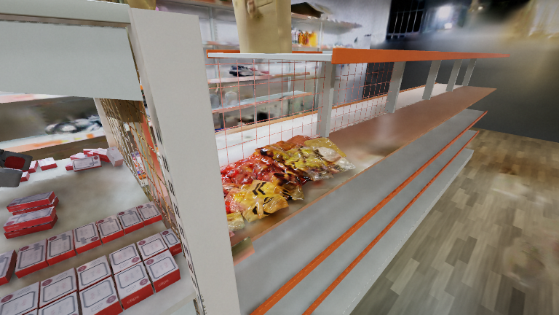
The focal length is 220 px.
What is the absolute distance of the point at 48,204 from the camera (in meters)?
0.51

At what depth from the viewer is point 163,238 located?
41.5 centimetres

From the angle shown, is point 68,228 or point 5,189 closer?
point 68,228

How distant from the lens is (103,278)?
33.8cm

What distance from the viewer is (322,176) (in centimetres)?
68.1

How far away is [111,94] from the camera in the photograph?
0.21 meters

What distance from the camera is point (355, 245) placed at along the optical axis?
1.20 m

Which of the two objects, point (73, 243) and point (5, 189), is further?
point (5, 189)

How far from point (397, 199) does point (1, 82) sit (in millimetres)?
1792

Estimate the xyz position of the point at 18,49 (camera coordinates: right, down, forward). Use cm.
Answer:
(-19.5, -8.1, 16.6)

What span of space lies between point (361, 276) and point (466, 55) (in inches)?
54.76

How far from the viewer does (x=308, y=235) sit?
2.939ft

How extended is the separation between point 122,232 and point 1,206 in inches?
13.74

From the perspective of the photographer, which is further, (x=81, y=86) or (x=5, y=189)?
(x=5, y=189)

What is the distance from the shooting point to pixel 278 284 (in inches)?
27.68

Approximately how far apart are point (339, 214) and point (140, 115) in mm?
883

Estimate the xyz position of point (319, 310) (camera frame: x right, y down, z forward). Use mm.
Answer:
(207, 783, 1142)
